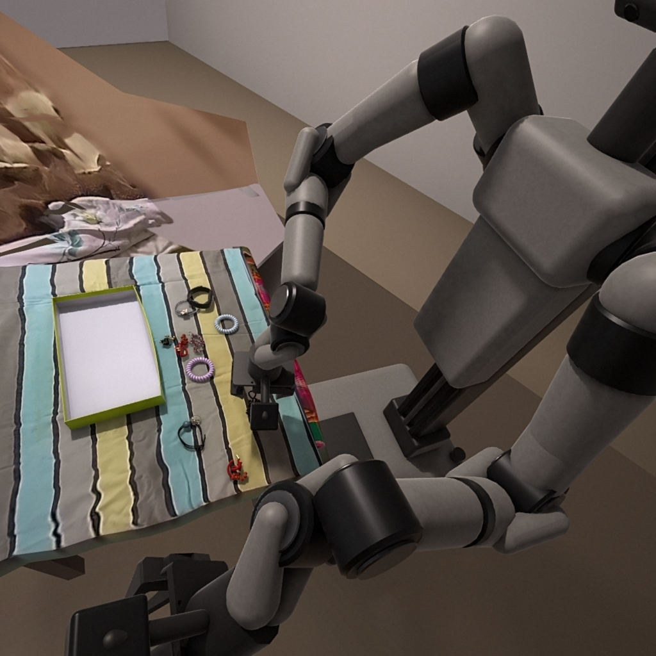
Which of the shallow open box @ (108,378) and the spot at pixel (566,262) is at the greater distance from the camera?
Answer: shallow open box @ (108,378)
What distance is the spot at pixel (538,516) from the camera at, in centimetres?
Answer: 40.3
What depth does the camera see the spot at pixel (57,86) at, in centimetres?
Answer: 127.4
